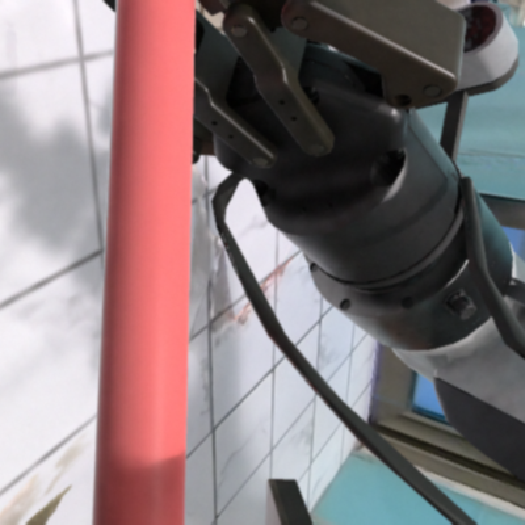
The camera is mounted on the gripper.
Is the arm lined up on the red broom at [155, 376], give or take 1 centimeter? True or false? False.
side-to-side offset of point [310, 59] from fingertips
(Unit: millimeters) Laterally, point [310, 59] lies away from the gripper tips by 56 millimeters right.
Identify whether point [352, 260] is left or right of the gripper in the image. To center on point [352, 260], the arm must translate right.
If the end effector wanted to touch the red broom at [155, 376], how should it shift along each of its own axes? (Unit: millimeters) The TCP reaches the red broom at [155, 376] after a tool-frame translation of 5 millimeters right, 29 millimeters up and 10 millimeters forward.
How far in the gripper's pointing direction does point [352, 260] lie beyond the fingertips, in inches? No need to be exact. The approach-axis offset between the TCP and point [352, 260] is 4 inches.
